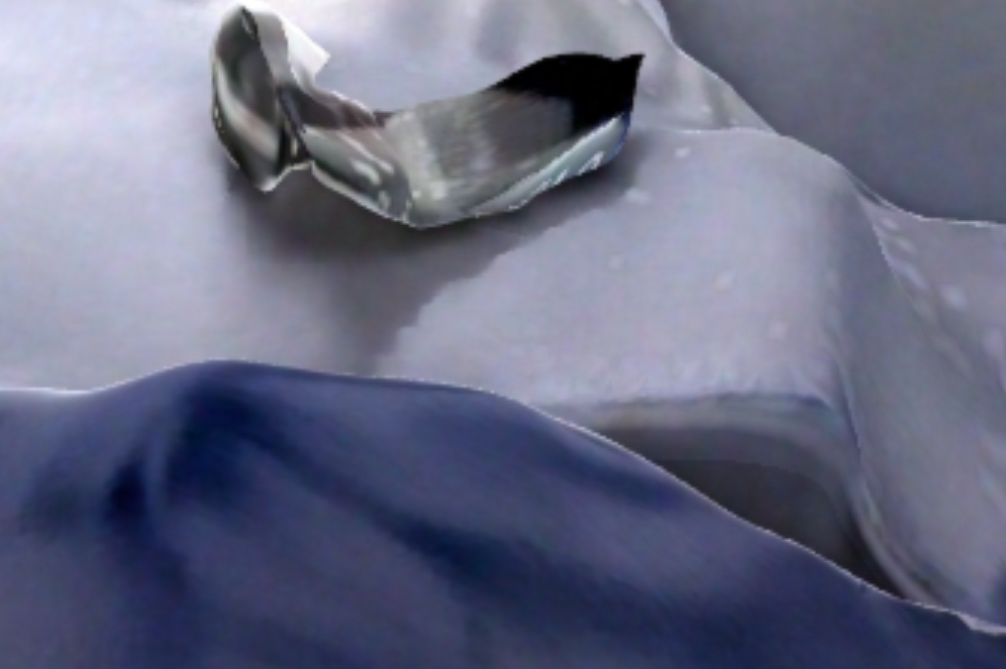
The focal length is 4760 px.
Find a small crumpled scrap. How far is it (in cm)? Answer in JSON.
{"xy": [495, 174], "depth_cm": 147.2}
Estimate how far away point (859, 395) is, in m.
1.443
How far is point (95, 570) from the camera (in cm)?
130.3
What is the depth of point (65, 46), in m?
1.534
